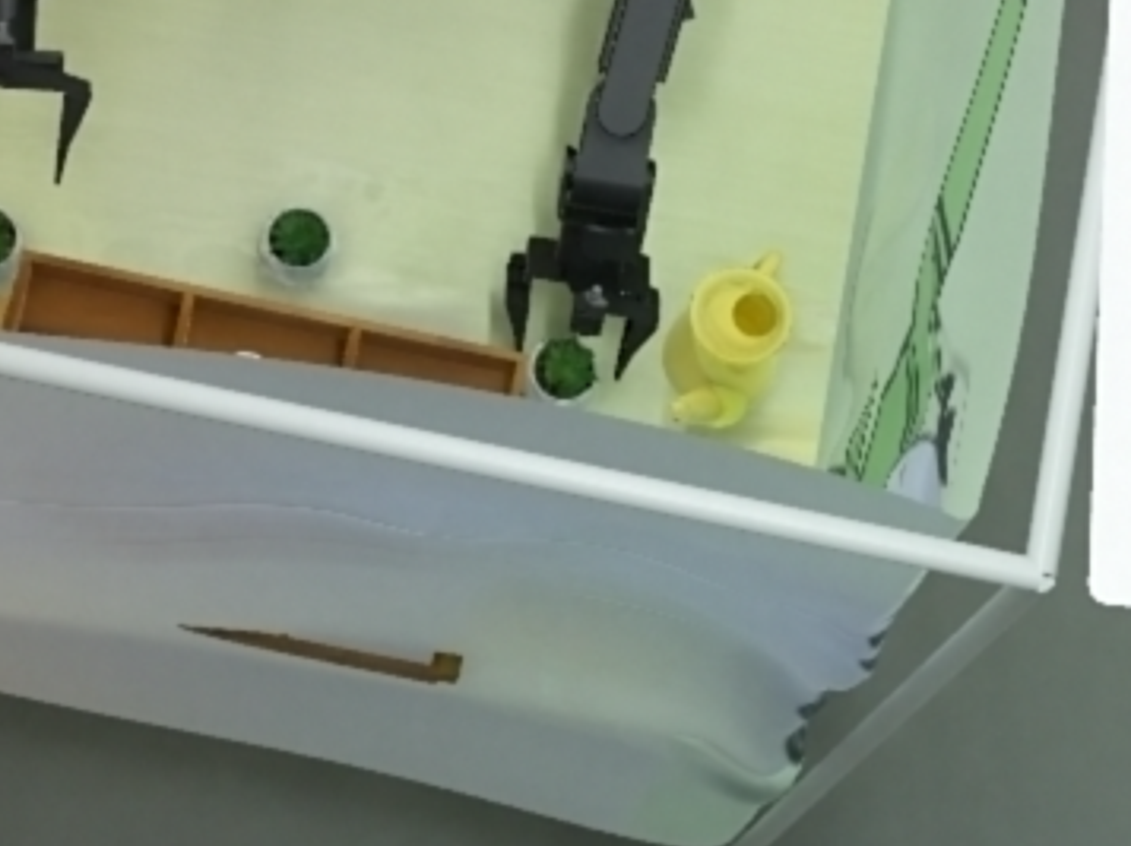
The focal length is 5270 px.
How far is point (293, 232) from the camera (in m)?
4.335
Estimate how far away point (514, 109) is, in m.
4.447
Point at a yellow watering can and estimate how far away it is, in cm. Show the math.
Location: (723, 343)
Opposite edges: (727, 269), (727, 424)
Span in pixels = 424 - 269 = 155 px
True span ~ 13.3 cm
Distance from the camera = focal length * true span / span in pixels = 5270 * 13.3 / 155 = 452.2 cm
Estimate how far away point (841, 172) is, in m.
4.468
